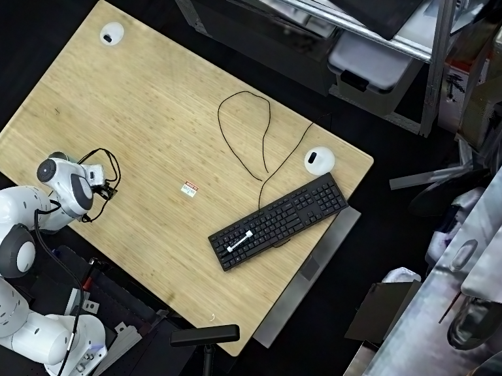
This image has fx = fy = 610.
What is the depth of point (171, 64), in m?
2.214
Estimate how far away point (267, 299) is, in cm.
191.0
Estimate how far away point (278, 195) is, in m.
1.985
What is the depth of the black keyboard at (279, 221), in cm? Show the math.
True size ≈ 44.2 cm
Edge pixels: (216, 255), (340, 190)
Apparent size = √((340 - 216)² + (255 - 190)²) = 140 px
Distance from the camera = focal length · true size / apparent size = 610 · 44.2 / 140 = 192.6 cm
